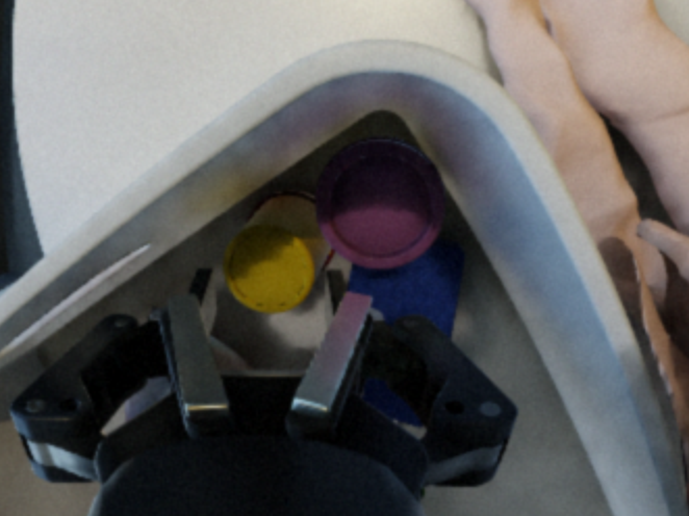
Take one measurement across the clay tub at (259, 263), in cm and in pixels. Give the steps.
Real size ≈ 3.4 cm
Edges: (243, 227), (318, 276)
Apparent size = √((318 - 243)² + (276 - 227)²) = 90 px
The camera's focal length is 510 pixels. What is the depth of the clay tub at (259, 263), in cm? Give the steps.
Depth = focal length × real size / apparent size = 510 × 3.4 / 90 = 19.3 cm
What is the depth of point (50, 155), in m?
0.268
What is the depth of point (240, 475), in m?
0.074
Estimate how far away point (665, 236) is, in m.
0.141
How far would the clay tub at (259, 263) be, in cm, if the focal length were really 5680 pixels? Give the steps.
Depth = focal length × real size / apparent size = 5680 × 3.4 / 90 = 214.6 cm
